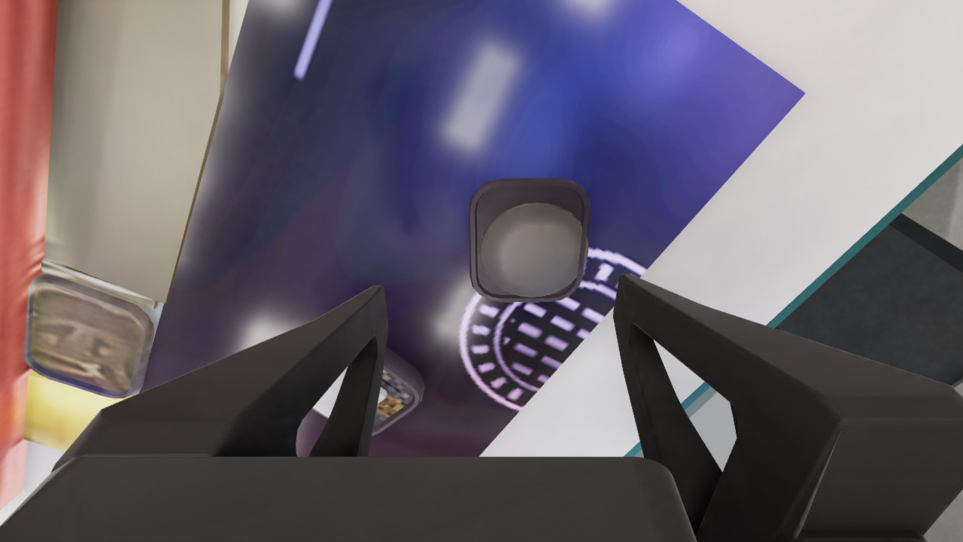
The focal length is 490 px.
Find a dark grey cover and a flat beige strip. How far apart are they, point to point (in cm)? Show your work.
Dark grey cover: pixel (519, 257), depth ≈ 15.2 cm
Flat beige strip: pixel (127, 200), depth ≈ 14.8 cm
Gap in the image plane ≈ 11.9 cm
Depth gap = 15.2 - 14.8 = 0.4 cm
Straight-line distance = sqrt(gap in the image plane^2 + depth gap^2) = sqrt(11.9^2 + 0.4^2) = 11.9 cm
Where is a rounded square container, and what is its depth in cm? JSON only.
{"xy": [77, 327], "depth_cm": 17.3}
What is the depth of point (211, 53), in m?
0.13
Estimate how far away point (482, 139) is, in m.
0.14
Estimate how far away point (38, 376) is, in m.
0.19
